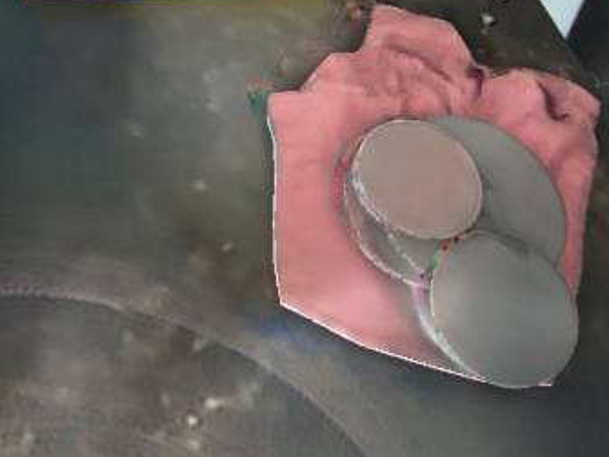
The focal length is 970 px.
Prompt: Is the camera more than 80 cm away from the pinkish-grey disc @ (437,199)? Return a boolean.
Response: false

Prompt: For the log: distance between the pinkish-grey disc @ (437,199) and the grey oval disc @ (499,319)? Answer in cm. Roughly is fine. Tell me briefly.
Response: 6 cm

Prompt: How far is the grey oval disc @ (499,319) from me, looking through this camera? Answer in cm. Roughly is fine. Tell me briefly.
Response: Close to 39 cm.

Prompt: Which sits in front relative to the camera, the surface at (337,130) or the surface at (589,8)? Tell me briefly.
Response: The surface at (337,130), I think.

